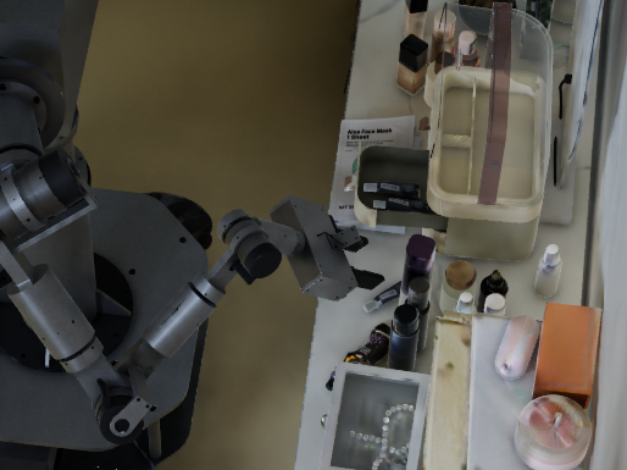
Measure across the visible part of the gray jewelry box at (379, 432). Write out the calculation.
Physical size ≈ 14.8 cm
Opposite edges: (320, 423), (421, 439)
Apparent size = √((421 - 320)² + (439 - 423)²) = 102 px
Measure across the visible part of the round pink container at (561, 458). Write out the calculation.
Physical size ≈ 10.1 cm
Opposite edges: (517, 425), (589, 443)
Apparent size = √((589 - 517)² + (443 - 425)²) = 74 px
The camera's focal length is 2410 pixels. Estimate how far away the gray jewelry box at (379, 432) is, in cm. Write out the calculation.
Depth = focal length · physical size / apparent size = 2410 · 14.8 / 102 = 349.7 cm
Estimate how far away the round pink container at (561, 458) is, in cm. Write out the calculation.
Depth = focal length · physical size / apparent size = 2410 · 10.1 / 74 = 328.9 cm
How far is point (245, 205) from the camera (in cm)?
466.6
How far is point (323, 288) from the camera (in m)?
3.434
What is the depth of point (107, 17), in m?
4.879
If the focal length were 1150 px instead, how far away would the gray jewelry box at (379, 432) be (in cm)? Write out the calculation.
Depth = focal length · physical size / apparent size = 1150 · 14.8 / 102 = 166.9 cm
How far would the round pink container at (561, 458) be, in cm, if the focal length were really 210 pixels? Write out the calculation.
Depth = focal length · physical size / apparent size = 210 · 10.1 / 74 = 28.7 cm
